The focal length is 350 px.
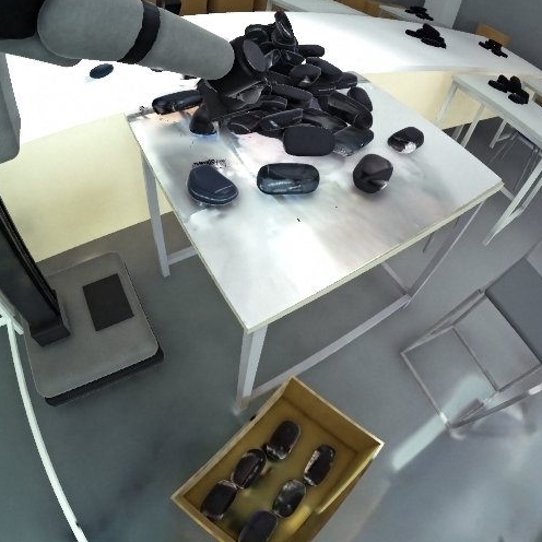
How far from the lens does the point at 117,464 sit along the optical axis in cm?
101.5

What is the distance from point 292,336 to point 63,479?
41.58 inches

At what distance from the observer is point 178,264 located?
153.7cm

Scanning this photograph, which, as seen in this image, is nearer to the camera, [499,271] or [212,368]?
[212,368]

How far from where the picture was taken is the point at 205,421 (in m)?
1.16

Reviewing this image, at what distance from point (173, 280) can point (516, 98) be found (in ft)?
6.84

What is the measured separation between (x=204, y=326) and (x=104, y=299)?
1.357 ft

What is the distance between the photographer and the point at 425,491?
1.06 meters

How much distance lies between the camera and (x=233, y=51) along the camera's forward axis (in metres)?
0.34

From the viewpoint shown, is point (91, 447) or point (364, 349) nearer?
point (91, 447)

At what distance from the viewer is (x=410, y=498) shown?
104.0cm

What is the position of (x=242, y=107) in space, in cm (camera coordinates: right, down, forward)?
(-5.2, -27.4, 54.5)

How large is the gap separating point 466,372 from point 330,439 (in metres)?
0.71

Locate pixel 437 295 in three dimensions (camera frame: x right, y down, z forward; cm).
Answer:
(82.7, 13.7, 160.8)

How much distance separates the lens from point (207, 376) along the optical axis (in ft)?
4.14

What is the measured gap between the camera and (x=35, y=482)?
0.90 meters
